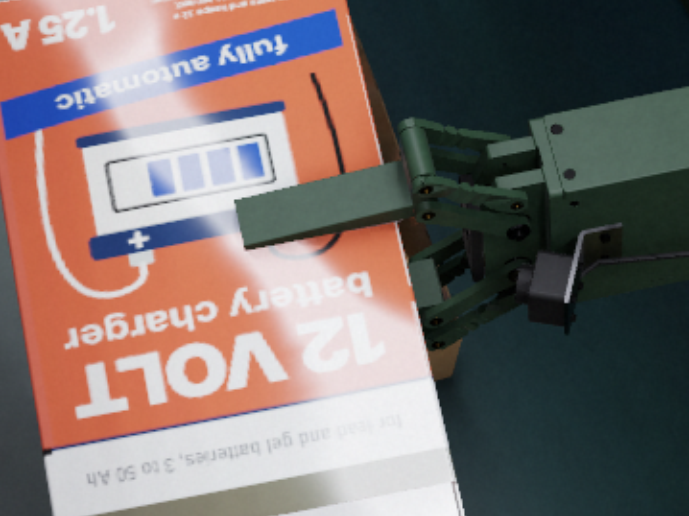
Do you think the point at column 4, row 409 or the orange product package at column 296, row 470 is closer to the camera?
The orange product package at column 296, row 470
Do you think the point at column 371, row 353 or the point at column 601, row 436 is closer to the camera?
The point at column 371, row 353
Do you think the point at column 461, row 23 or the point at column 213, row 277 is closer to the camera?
The point at column 213, row 277
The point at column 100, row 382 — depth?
5.0 ft
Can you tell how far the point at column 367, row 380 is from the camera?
4.9 ft
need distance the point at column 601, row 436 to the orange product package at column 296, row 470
1.2 ft
